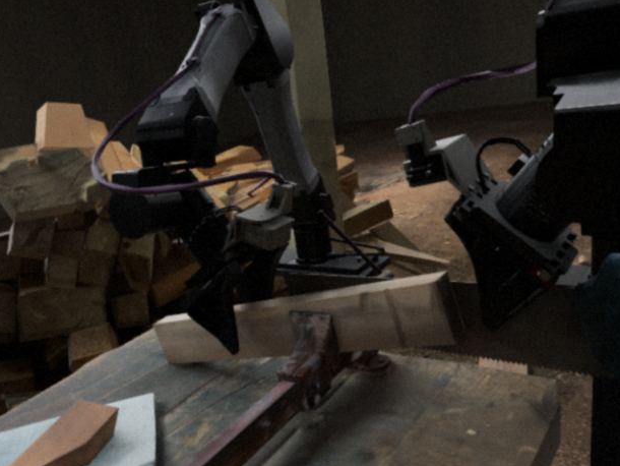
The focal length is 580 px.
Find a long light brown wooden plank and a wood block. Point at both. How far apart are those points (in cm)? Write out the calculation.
Long light brown wooden plank: at (361, 318), depth ≈ 57.7 cm
Wood block: at (54, 117), depth ≈ 116.4 cm
Gap across the image ≈ 62.4 cm
Depth gap = 116.4 − 57.7 = 58.7 cm
Distance = √(gap across the image² + depth gap²) = √(62.4² + 58.7²) = 85.7 cm
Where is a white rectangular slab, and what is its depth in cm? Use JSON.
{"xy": [136, 447], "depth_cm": 61.9}
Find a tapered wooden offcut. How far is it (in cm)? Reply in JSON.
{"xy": [75, 443], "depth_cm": 60.5}
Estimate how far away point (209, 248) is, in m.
0.65
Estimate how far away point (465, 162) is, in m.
0.48
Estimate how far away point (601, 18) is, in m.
0.36
